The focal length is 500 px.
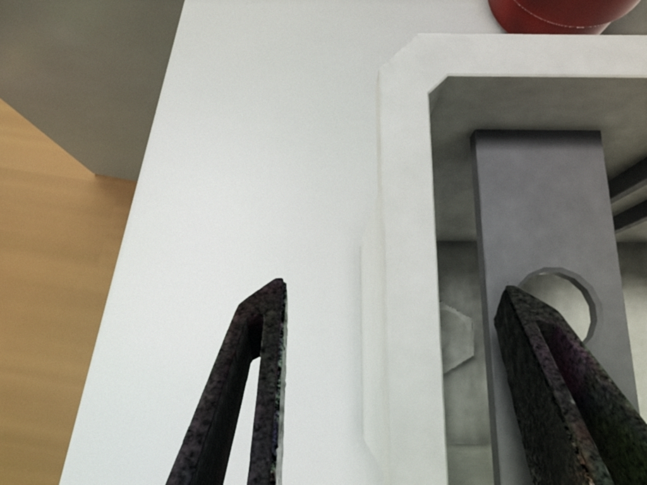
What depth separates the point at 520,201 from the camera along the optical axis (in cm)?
12.1

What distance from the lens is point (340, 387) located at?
22.6 cm

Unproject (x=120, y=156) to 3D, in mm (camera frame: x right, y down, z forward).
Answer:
(-371, -157, 907)

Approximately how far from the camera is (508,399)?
0.11 metres

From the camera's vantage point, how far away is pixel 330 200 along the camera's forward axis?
0.25 meters

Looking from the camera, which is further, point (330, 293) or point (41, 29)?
point (41, 29)

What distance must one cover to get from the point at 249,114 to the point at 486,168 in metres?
0.16

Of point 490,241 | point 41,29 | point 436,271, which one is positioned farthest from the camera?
point 41,29

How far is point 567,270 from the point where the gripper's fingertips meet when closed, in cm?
5.0

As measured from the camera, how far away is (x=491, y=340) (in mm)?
113

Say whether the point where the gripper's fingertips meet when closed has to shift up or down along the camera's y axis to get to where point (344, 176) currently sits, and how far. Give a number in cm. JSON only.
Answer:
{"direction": "up", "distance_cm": 4.4}

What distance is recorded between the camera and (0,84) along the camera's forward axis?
27.52 inches

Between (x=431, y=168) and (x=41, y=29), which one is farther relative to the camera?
(x=41, y=29)

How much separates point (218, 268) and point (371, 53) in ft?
0.46

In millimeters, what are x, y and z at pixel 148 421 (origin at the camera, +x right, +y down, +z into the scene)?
(-78, 80, 222)

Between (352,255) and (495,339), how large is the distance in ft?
0.43

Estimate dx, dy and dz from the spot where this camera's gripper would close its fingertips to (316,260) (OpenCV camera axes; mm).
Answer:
(-16, -2, 146)

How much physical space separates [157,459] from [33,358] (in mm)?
898

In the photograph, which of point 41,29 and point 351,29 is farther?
point 41,29

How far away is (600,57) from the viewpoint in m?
0.10

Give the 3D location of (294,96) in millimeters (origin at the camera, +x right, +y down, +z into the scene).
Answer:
(-15, -77, 261)

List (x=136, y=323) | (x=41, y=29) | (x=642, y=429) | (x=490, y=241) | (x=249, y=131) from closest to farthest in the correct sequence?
(x=642, y=429) → (x=490, y=241) → (x=136, y=323) → (x=249, y=131) → (x=41, y=29)

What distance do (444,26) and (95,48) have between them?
17.41 inches

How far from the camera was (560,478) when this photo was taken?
0.07 m

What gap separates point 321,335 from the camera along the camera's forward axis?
232mm

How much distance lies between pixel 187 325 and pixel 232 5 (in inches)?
6.90

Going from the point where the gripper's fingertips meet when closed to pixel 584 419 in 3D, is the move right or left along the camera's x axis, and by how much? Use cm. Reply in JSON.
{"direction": "right", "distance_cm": 2.7}
